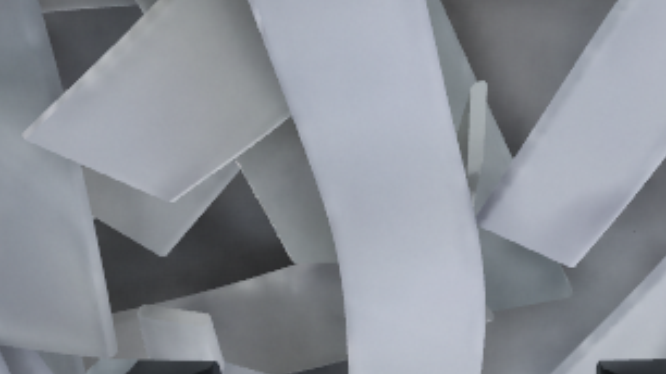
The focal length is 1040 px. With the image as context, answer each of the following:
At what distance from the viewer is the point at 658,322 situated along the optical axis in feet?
0.768

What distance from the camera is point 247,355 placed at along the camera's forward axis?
11.11 inches

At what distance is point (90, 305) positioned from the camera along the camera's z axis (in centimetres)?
22.9

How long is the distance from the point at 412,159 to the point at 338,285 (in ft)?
0.262

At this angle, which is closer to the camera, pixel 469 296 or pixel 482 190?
pixel 469 296

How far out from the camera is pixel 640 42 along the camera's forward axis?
184 millimetres

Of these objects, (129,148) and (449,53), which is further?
(449,53)

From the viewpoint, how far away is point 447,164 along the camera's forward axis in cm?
19.4

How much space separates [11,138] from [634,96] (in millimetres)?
121

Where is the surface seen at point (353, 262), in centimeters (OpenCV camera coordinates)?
(0.4, 1.5, 20.6)

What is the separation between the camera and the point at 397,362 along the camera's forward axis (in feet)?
0.745

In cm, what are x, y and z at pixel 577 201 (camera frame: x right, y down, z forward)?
(4.8, 0.3, 20.0)

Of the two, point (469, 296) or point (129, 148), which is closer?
point (129, 148)

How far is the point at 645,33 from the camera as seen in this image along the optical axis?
0.183 m

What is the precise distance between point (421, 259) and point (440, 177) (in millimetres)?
21

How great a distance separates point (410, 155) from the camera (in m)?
0.191

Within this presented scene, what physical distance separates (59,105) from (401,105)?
0.197 ft
